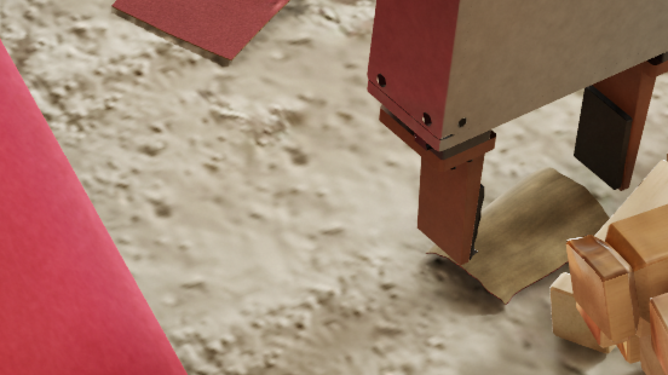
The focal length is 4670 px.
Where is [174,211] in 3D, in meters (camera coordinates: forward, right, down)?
(1.847, -0.063, 0.009)

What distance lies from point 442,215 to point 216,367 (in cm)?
10.4

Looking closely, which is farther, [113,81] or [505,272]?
[113,81]

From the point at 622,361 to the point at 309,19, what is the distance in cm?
25.0

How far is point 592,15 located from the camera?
172.5 centimetres

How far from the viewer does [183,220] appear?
1843 mm

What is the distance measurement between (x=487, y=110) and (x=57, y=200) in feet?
0.715

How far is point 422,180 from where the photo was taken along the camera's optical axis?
1.775m

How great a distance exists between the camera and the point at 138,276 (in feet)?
5.969

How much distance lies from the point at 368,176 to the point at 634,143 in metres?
0.113

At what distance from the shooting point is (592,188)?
72.34 inches

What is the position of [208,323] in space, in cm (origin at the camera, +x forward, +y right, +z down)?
(179.5, -4.8, 5.2)

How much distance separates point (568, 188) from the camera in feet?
5.979

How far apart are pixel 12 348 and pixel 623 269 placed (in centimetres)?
27.1

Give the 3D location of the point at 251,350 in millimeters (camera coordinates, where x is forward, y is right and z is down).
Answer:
(1781, -32, 62)

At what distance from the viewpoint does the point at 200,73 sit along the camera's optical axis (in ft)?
6.275

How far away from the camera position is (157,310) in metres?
1.803

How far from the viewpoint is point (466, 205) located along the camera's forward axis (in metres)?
1.758

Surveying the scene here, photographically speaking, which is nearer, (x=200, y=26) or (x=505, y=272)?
(x=505, y=272)

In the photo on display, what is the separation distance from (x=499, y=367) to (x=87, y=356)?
0.157 meters
